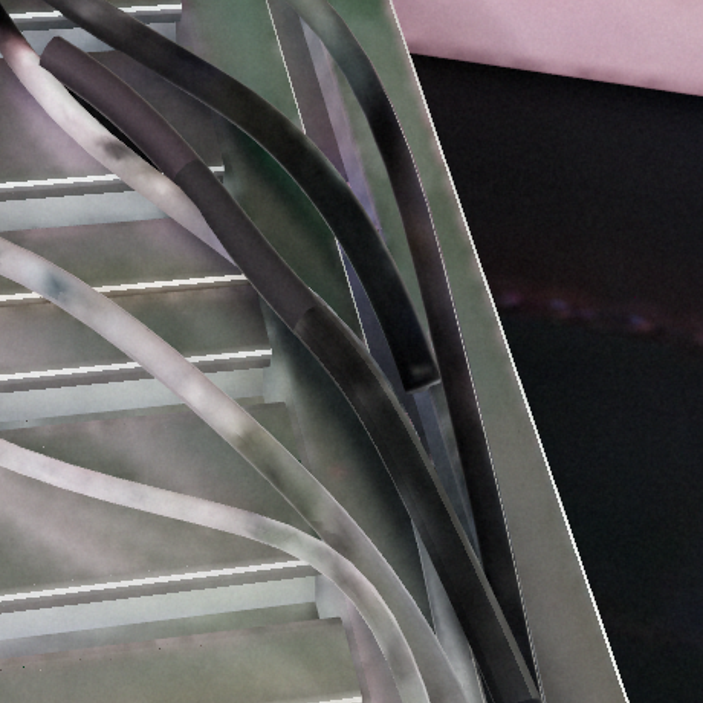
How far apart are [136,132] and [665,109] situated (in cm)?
17.4

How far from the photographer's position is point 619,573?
44.2 cm

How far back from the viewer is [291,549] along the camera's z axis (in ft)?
1.094

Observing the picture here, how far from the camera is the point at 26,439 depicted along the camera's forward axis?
13.88 inches

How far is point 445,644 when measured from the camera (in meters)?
0.337

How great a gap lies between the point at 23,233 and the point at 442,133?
15.0cm

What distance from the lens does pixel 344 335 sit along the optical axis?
14.26 inches

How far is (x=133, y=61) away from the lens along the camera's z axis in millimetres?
405

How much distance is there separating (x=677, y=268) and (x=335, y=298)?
136 mm

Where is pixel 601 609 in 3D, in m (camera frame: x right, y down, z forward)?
(0.048, 0.049, 0.436)

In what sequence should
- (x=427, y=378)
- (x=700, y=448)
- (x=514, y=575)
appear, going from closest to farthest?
(x=514, y=575) → (x=427, y=378) → (x=700, y=448)

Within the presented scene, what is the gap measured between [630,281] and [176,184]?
0.454 feet

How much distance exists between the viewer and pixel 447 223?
0.393 m

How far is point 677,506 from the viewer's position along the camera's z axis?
1.488 ft

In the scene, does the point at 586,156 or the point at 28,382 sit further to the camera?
the point at 586,156

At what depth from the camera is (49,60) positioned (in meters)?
0.393

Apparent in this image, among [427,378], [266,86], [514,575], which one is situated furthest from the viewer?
[266,86]

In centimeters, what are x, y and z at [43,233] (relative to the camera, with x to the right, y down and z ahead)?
(-5.1, -2.0, 37.8)

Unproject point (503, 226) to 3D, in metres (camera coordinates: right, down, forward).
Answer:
(0.033, -0.027, 0.492)

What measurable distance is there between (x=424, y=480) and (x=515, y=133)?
178 millimetres

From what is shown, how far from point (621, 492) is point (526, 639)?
120 millimetres

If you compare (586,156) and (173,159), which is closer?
(173,159)

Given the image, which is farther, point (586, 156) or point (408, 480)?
point (586, 156)
